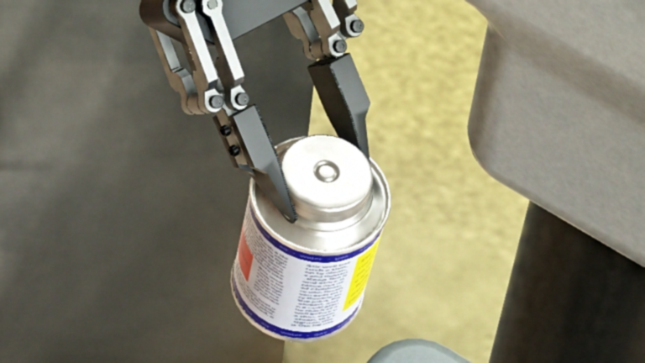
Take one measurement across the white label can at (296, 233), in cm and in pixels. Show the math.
Real size ~ 6.4 cm
Edges: (244, 218), (374, 257)
Size in the image = sqrt((374 - 244)**2 + (257 - 218)**2) = 136 px
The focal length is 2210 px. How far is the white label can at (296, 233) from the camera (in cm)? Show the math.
Distance = focal length * real size / size in the image = 2210 * 6.4 / 136 = 104.0 cm
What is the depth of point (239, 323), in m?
2.367
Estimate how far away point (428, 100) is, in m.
2.815
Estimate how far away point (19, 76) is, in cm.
201.8
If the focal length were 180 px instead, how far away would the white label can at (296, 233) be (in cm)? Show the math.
Distance = focal length * real size / size in the image = 180 * 6.4 / 136 = 8.5 cm
